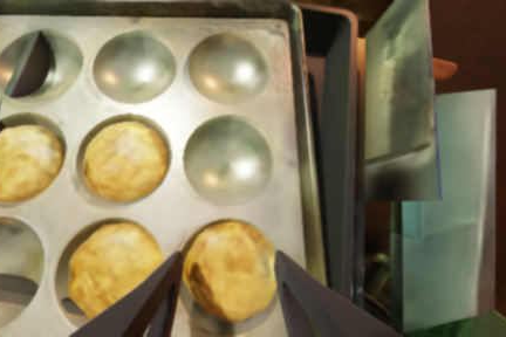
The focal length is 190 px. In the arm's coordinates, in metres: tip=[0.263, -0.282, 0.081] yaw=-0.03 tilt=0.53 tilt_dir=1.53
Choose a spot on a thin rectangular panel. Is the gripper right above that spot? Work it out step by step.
Thin rectangular panel: at (424, 172)
Going straight down, the gripper lands at: (228, 256)
Gap right in the image ~ 0.138 m
Gap up in the image ~ 0.052 m
Image right, in the arm's axes = (cos(yaw), sin(yaw)) = (cos(-0.03), sin(-0.03)) = (1.000, -0.030)
Image up, in the arm's axes = (-sin(yaw), cos(yaw)) = (0.030, 1.000)
Move = gap right * image right + gap up * image up = 0.138 * (1.000, -0.030) + 0.052 * (0.030, 1.000) = (0.140, 0.048) m
Target = tip + move = (0.263, -0.282) + (0.140, 0.048) = (0.403, -0.234) m
Distance to move = sqrt(0.140**2 + 0.048**2) = 0.148 m
Lined up (within 0.02 m)? 0.148 >= 0.02, so no
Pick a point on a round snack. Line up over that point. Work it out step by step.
Round snack: at (122, 151)
Going straight down, the gripper lands at: (228, 256)
Gap right in the image ~ -0.069 m
Gap up in the image ~ 0.064 m
Image right, in the arm's axes = (cos(yaw), sin(yaw)) = (cos(-0.03), sin(-0.03)) = (1.000, -0.030)
Image up, in the arm's axes = (-sin(yaw), cos(yaw)) = (0.030, 1.000)
Move = gap right * image right + gap up * image up = -0.069 * (1.000, -0.030) + 0.064 * (0.030, 1.000) = (-0.067, 0.066) m
Target = tip + move = (0.263, -0.282) + (-0.067, 0.066) = (0.196, -0.216) m
Distance to move = sqrt((-0.067)**2 + 0.066**2) = 0.094 m
Lined up already (within 0.02 m)? 0.094 >= 0.02, so no
